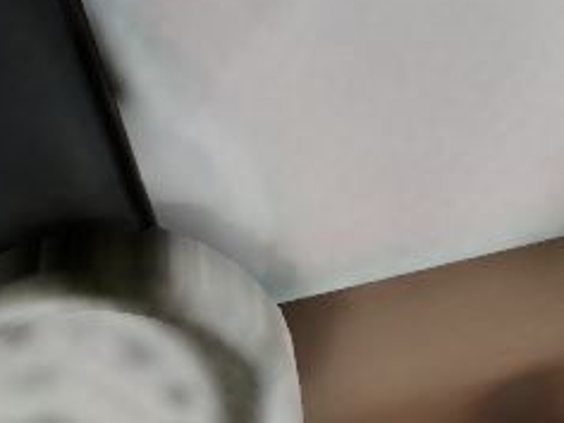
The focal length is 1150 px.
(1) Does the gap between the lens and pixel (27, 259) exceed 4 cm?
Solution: Yes.
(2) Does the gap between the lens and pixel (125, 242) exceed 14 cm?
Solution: No.
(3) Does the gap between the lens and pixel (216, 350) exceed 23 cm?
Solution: No.
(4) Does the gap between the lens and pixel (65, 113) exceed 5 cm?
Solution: Yes.
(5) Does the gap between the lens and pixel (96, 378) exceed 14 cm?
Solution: No.
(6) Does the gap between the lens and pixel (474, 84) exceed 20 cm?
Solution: No.
